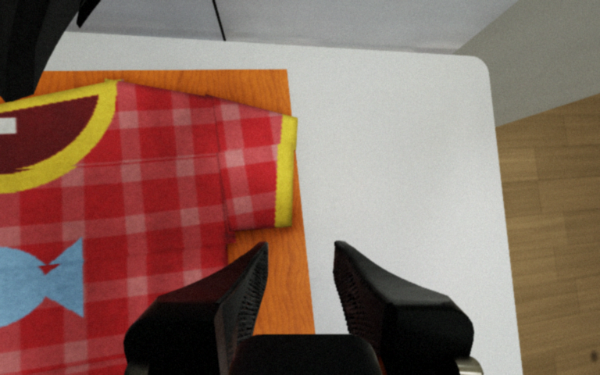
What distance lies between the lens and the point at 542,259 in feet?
4.012

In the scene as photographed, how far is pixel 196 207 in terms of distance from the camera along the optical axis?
0.161m

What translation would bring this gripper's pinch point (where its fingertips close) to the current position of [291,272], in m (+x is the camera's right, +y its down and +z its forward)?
(-0.008, 0.033, 0.050)

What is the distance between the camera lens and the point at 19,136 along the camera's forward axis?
14.6cm

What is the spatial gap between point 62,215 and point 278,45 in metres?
0.298

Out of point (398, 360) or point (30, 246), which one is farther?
point (30, 246)

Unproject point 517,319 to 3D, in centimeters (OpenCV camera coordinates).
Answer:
(128.8, 78.4, 117.0)

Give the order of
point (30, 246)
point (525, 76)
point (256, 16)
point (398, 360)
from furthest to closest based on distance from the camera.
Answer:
point (525, 76), point (256, 16), point (30, 246), point (398, 360)

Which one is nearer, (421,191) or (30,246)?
(30,246)

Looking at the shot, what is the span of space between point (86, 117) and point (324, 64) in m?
0.274

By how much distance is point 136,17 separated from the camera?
24.1 cm

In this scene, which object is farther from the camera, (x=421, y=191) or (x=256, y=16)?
(x=421, y=191)

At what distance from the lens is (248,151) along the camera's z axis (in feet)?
0.555

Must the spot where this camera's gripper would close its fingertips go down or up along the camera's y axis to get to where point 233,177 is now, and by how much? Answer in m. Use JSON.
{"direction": "up", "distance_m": 0.049}

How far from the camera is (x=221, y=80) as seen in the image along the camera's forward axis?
175 mm

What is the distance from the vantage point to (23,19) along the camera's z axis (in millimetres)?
10

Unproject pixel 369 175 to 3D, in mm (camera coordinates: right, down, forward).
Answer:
(101, -18, 288)

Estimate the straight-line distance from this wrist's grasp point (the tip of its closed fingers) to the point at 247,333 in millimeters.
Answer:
51

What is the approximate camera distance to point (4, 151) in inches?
5.67

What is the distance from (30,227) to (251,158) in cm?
16.6

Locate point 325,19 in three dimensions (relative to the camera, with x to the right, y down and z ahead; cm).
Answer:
(3.5, -22.9, 26.9)

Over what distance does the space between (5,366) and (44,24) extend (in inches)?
10.34

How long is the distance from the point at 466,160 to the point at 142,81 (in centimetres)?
42.6

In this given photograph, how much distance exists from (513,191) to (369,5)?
5.215 feet

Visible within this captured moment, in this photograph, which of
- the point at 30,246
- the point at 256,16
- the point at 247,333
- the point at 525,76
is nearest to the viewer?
the point at 247,333

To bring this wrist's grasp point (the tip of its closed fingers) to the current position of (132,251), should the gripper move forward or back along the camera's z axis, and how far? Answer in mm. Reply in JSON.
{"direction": "forward", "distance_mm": 29}

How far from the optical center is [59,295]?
0.470ft
